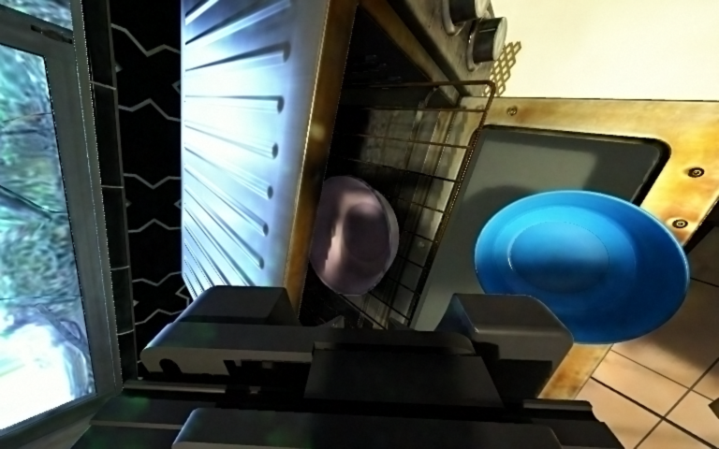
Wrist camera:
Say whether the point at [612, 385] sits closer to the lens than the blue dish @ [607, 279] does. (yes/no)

no

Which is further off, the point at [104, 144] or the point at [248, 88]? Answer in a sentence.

Of the point at [104, 144] and the point at [248, 88], the more remote from the camera is the point at [104, 144].

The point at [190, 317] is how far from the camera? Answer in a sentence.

The z-distance from the camera to the point at [190, 317] is 1.7 inches.

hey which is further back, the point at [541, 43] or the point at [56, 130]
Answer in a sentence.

Of the point at [541, 43] and the point at [56, 130], the more remote from the camera is the point at [56, 130].

